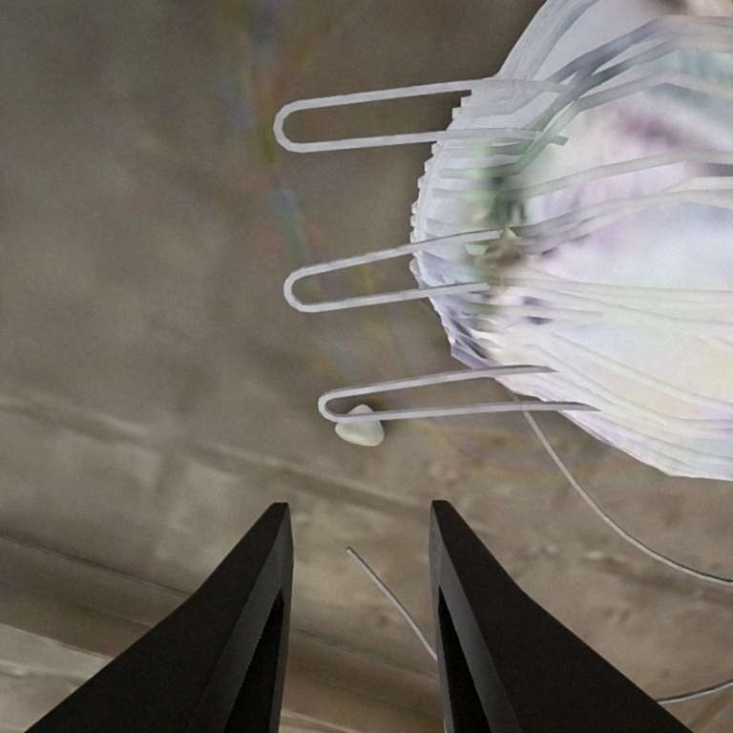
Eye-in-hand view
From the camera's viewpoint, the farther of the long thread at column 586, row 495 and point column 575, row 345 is the long thread at column 586, row 495.
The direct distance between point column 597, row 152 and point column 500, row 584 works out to 0.055 m.
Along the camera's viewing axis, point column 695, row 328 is 0.077 m out.
